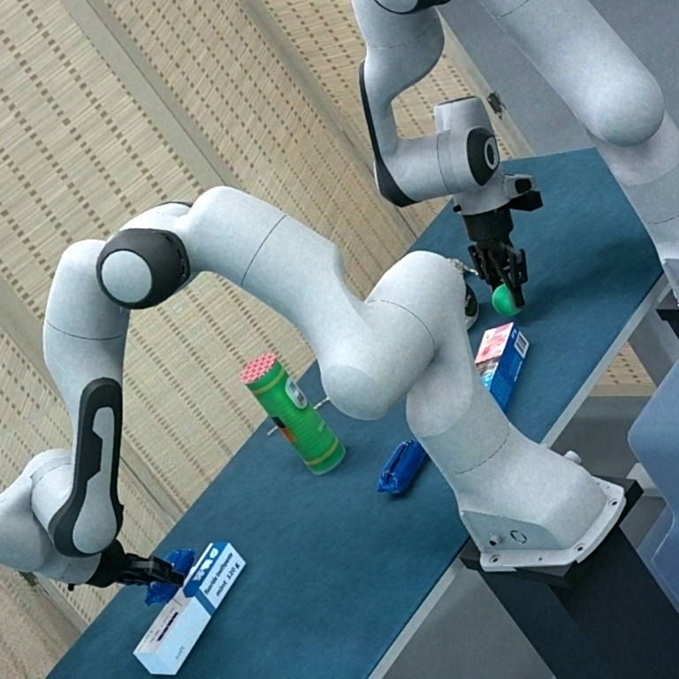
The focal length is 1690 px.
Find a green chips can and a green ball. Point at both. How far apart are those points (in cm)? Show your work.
Green chips can: at (294, 411), depth ≈ 264.9 cm
Green ball: at (499, 301), depth ≈ 269.2 cm
Difference across the image ≈ 36.8 cm
Depth difference = 269.2 - 264.9 = 4.3 cm
Total distance = sqrt(difference across the image^2 + depth difference^2) = sqrt(36.8^2 + 4.3^2) = 37.1 cm
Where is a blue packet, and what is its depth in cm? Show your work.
Location: (157, 591)
Edge pixels: (145, 592), (172, 598)
Size in the image = sqrt((172 - 145)^2 + (598 - 592)^2) = 28 px
True size ≈ 4.0 cm
Depth = focal length * true size / size in the image = 1690 * 4.0 / 28 = 241.4 cm
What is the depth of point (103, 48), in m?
3.02
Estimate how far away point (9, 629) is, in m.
2.78
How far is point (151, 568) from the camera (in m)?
2.43
